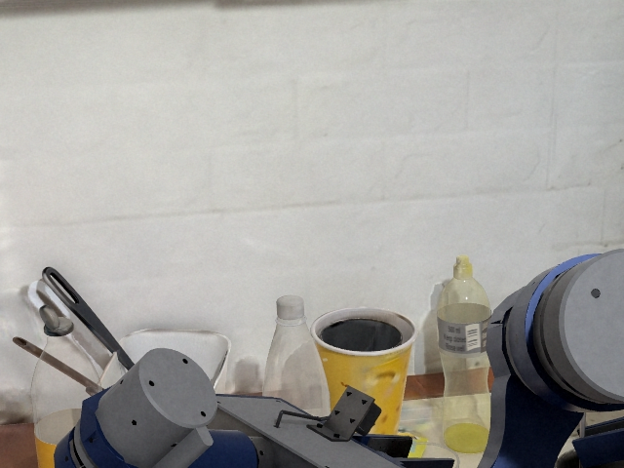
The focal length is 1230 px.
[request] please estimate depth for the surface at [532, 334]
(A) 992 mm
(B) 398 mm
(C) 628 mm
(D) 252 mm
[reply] (C)
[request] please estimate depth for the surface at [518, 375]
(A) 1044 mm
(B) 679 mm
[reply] (B)
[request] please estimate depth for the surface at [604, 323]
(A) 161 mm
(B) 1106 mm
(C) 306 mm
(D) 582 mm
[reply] (D)
